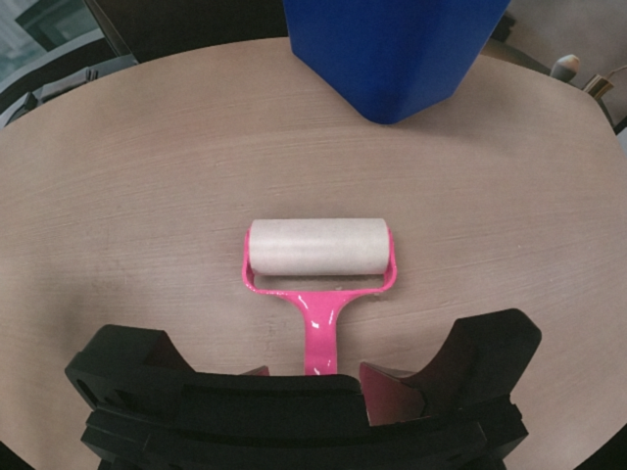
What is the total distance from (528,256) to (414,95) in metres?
0.201

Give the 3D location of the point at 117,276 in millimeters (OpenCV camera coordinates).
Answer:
(-194, 41, 225)

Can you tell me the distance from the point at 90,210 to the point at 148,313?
0.151 meters

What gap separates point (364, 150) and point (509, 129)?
211 mm

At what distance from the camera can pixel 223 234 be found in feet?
0.780

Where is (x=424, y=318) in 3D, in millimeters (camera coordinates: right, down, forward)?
(94, 70, 214)

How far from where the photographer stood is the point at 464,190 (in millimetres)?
251

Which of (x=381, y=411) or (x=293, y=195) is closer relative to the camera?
(x=381, y=411)

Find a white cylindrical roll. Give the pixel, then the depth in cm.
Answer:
[350,242], 19.0 cm

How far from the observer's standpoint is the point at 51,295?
216 mm

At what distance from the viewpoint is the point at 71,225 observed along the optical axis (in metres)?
0.243

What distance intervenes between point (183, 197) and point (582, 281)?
458mm

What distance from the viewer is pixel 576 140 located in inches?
11.15

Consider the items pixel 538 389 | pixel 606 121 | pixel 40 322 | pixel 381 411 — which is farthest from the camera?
pixel 606 121

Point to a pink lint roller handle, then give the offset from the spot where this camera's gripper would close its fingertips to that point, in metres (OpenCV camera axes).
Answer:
(316,356), offset (0.002, -0.002, 0.016)

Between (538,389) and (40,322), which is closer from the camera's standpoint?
(538,389)

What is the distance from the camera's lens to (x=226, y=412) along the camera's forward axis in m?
0.035

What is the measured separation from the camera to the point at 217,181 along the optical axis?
25.5cm

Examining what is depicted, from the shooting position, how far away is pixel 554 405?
176mm
